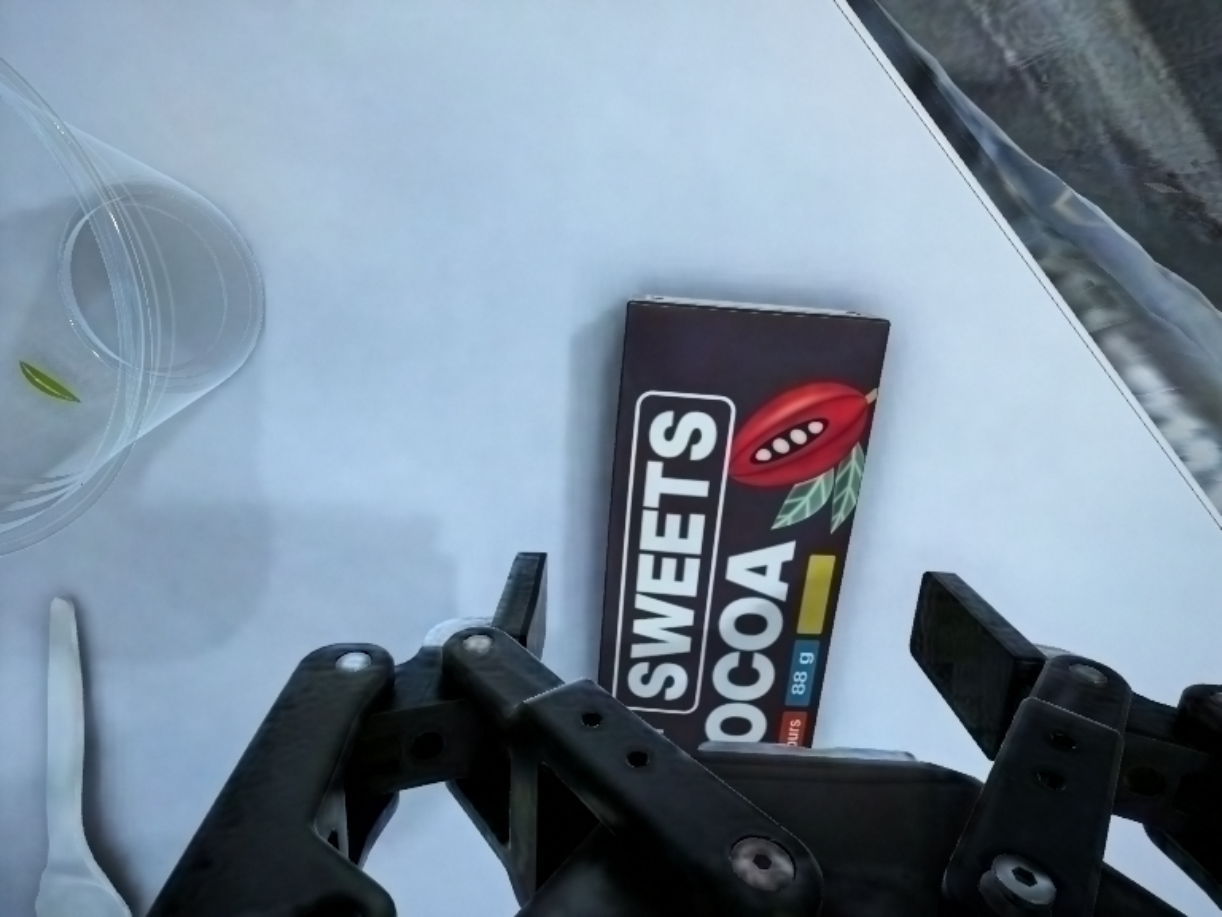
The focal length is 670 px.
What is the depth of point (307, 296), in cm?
18.1
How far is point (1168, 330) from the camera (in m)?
0.188
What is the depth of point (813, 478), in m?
0.170
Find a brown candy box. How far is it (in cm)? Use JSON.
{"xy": [770, 540], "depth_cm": 17.5}
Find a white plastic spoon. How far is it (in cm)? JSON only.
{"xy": [70, 882], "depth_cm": 23.3}
